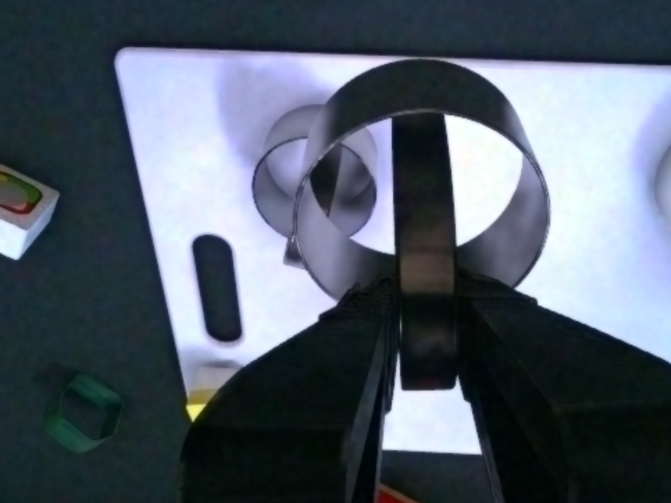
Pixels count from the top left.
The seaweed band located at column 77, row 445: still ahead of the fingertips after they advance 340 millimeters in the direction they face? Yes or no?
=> No
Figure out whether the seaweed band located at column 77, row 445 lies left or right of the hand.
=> Left
